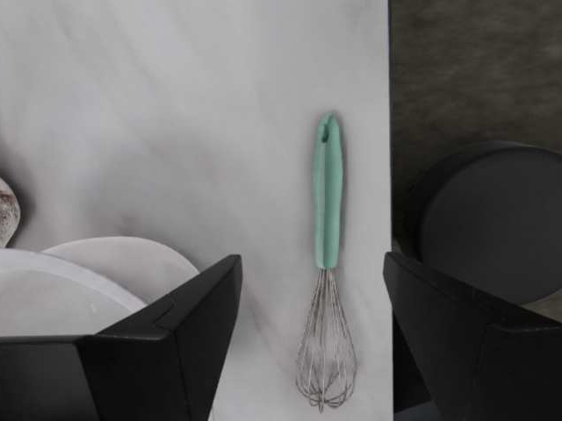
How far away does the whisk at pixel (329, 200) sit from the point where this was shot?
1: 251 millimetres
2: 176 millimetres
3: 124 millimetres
1
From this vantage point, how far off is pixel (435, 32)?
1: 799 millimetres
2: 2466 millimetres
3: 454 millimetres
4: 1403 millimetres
1
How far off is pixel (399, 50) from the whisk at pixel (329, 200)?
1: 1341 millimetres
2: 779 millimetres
2
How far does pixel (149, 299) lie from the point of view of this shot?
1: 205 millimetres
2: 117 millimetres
1
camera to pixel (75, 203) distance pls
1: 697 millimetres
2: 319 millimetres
2
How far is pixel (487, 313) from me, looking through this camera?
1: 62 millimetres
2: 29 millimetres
1
